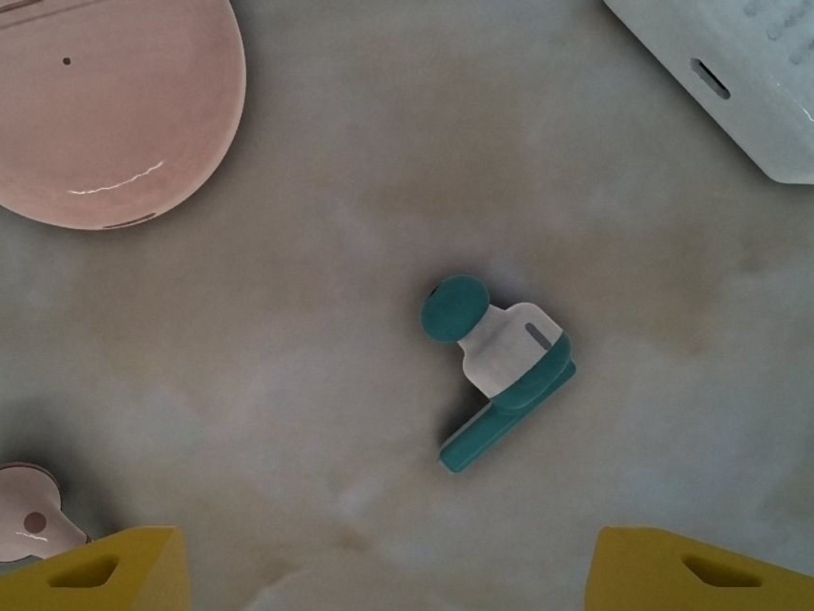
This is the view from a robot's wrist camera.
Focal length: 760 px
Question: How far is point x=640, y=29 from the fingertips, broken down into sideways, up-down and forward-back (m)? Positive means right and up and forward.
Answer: 0.05, 0.05, 0.07

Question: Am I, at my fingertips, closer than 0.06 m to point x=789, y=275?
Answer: no

